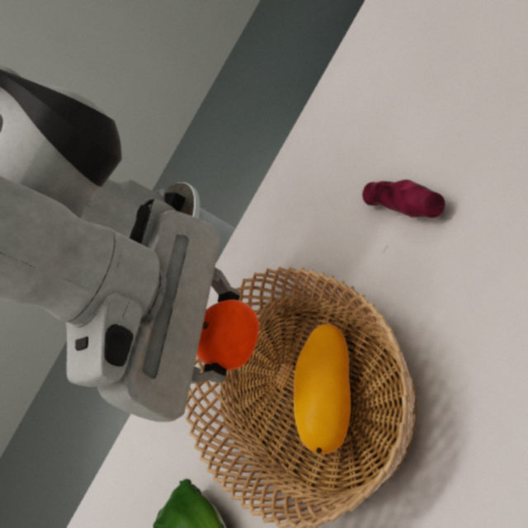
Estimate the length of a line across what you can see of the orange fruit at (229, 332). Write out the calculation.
Physical span ≈ 6.8 cm
Opposite edges: (223, 367), (236, 300)
Span in the image = √((236 − 223)² + (367 − 300)²) = 68 px
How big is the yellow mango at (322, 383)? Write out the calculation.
Physical span ≈ 12.5 cm
Opposite edges: (322, 325), (322, 453)
Span in the image = 453 − 325 = 128 px
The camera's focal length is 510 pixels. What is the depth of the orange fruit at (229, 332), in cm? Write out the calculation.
Distance = focal length × physical span ÷ span in the image = 510 × 6.8 ÷ 68 = 51.0 cm
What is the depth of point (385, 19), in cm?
72.6
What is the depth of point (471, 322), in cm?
44.3
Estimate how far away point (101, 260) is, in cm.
40.3
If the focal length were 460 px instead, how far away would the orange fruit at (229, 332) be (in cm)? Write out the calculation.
Distance = focal length × physical span ÷ span in the image = 460 × 6.8 ÷ 68 = 46.0 cm
